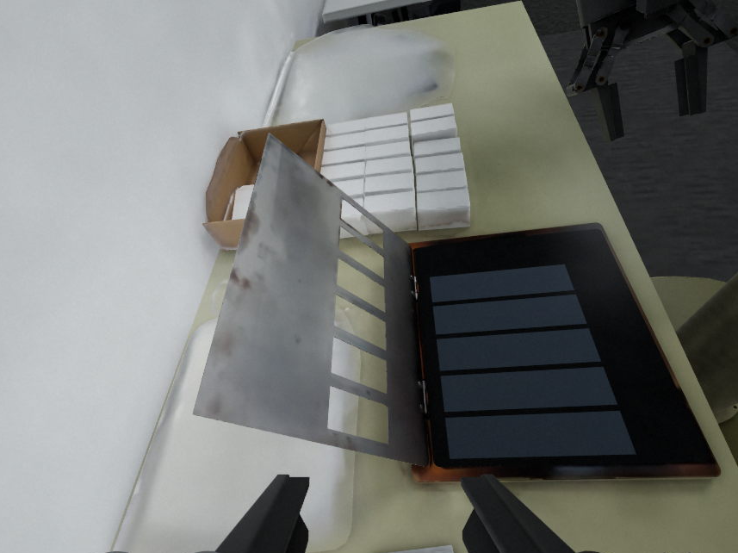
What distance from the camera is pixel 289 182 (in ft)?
1.252

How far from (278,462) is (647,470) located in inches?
14.12

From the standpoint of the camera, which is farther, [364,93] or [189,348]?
[364,93]

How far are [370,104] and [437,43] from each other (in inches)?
11.02

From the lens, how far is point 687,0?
34.2 cm

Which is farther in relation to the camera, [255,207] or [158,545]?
[158,545]

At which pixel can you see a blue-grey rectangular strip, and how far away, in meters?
(539, 354), 0.417 meters

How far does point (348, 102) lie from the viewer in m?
0.816

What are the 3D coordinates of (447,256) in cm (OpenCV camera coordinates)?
(10.9, -2.8, 52.1)

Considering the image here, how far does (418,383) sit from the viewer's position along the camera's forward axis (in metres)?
0.409

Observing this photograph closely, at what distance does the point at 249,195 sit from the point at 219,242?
0.099 m

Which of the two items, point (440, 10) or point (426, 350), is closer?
point (426, 350)

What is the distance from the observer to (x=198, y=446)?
1.399 ft

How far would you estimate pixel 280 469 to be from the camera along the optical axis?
397 mm

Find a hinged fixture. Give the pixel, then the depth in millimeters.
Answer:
(285,339), 295 millimeters

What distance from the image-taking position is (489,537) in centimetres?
11.7

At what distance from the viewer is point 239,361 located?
0.845 feet

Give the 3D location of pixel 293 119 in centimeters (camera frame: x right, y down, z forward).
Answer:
(-16.6, -34.2, 81.6)
